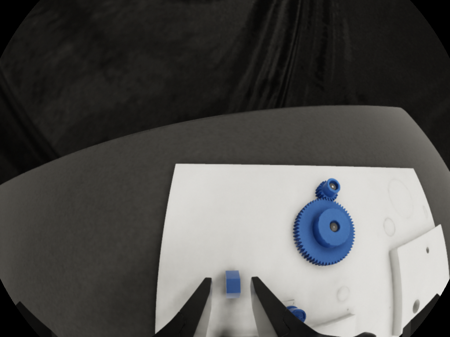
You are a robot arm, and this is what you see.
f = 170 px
Prompt: Is the gripper to the left of the large blue gear at (312, 245) in the image? Answer yes or no.
Response: yes

Prompt: Distance-wise, which is closer to the fingertips: the spot at (290, 283) or the small blue gear at (324, 192)?
Response: the spot at (290, 283)

Prompt: To center the spot at (403, 144) on the gripper's axis, what sideways and vertical motion is required? Report lengths in mm.
Response: right 358 millimeters and up 100 millimeters

Prompt: I'd like to know the vertical offset, gripper frame, from my fingers' line to the large blue gear at (312, 245). Report lengths in mm.
Response: up 6 millimeters

